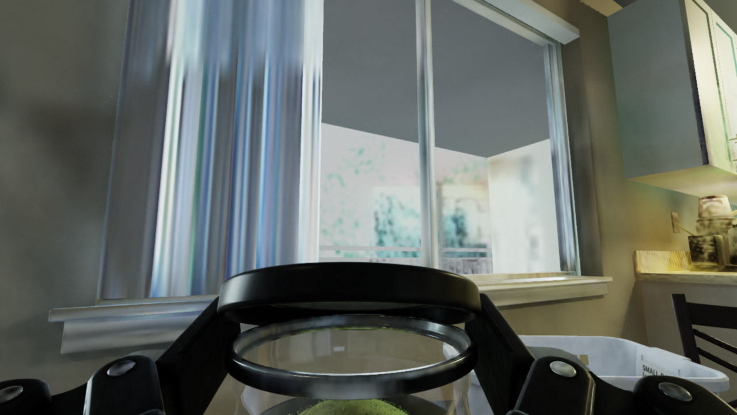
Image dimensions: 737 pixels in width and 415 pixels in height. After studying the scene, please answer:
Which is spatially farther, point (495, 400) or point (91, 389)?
point (495, 400)

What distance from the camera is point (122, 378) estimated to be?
0.069 metres

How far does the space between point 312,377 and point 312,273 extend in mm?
22

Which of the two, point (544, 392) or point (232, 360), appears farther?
point (232, 360)

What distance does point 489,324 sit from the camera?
0.094 m

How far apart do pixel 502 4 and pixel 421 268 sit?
1745 mm

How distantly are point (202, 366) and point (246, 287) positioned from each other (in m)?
0.029

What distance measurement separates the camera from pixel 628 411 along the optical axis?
0.068 meters

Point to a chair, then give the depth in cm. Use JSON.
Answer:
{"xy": [703, 314], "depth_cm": 82.8}

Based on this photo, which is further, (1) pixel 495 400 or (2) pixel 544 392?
(1) pixel 495 400

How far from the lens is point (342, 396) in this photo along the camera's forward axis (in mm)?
71

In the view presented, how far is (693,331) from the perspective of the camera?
2.703 ft

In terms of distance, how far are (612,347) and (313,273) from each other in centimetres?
62.6

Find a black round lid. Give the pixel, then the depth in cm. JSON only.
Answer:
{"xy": [371, 281], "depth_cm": 7.6}

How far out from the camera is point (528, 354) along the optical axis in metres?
0.081

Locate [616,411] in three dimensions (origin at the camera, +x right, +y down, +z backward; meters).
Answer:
(0.049, 0.040, -0.068)

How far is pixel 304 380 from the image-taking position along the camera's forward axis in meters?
0.073

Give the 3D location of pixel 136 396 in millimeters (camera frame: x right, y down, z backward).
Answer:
(-44, 35, -64)

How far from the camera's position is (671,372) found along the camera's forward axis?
42.1 cm
